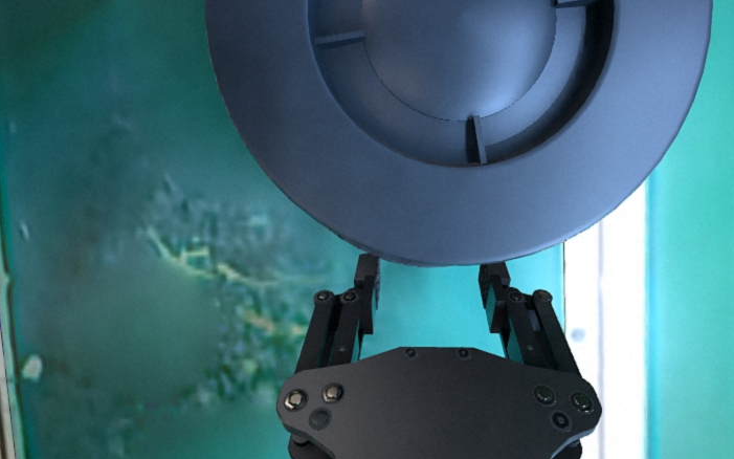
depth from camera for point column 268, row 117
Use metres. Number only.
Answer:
0.089
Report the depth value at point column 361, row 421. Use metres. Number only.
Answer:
0.109
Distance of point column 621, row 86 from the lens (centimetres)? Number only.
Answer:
8.0
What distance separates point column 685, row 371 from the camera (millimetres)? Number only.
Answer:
219
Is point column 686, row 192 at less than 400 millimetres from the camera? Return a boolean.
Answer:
True
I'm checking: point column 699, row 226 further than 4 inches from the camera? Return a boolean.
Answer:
True
